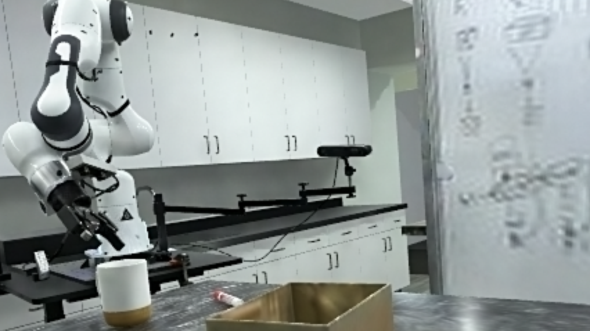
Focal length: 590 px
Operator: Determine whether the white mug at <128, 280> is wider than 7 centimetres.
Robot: yes
